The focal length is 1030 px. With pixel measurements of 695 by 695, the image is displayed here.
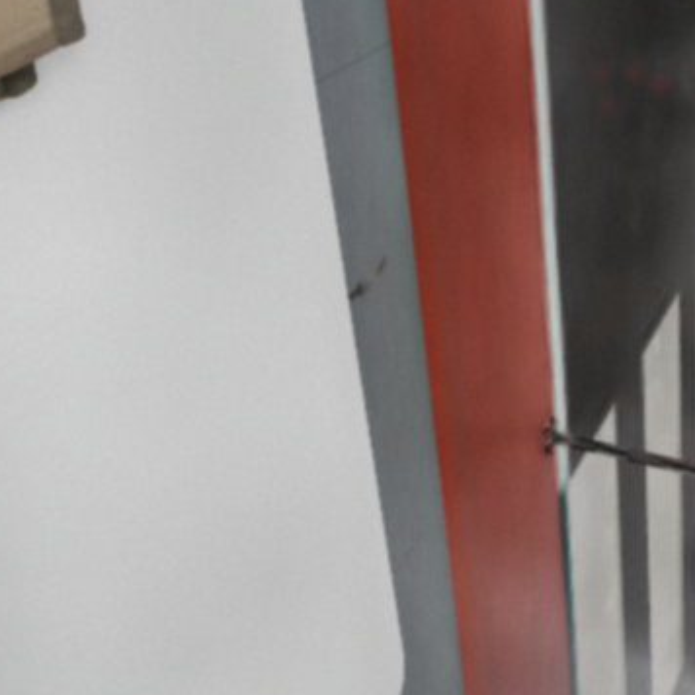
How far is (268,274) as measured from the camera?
0.54 meters

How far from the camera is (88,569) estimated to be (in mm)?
458

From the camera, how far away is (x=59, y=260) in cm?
40.6

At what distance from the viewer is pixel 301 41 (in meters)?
0.53

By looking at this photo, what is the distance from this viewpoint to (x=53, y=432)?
0.42m

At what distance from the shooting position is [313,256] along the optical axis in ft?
1.88

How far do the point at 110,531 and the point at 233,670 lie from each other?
0.481 feet

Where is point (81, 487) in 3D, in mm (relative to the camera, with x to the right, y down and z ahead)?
(-114, 59, 443)

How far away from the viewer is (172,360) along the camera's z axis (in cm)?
48.1

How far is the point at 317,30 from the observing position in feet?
6.45

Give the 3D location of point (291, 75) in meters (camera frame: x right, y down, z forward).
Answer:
(-0.029, -0.142, 0.524)

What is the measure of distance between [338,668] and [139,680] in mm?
203

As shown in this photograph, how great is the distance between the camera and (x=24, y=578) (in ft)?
1.39

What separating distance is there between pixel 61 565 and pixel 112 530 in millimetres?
31

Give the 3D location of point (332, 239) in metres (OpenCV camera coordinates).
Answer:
(-0.009, -0.062, 0.587)

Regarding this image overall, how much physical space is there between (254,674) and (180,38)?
1.149ft
